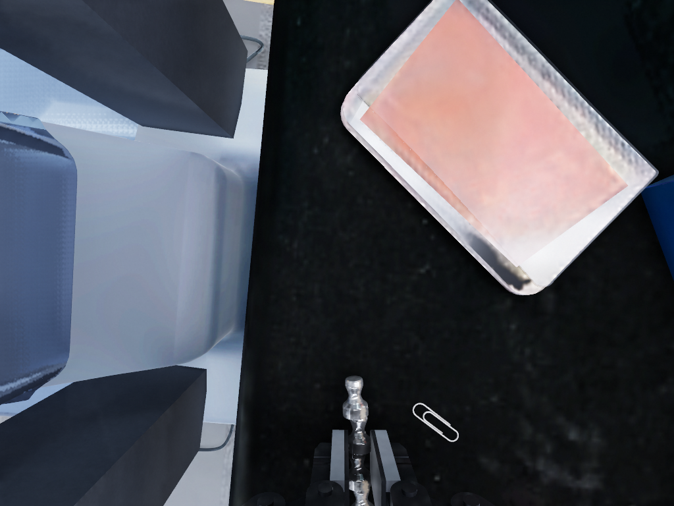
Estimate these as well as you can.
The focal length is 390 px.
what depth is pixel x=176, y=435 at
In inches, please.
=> 20.1
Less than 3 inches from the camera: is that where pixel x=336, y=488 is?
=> No
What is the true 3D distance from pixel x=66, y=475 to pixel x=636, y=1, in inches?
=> 20.1
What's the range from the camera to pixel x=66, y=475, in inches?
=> 13.2
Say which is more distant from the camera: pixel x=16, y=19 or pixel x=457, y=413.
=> pixel x=16, y=19
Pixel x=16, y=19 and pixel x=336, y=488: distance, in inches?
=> 14.6
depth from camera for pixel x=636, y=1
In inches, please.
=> 7.2
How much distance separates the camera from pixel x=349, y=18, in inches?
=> 7.2
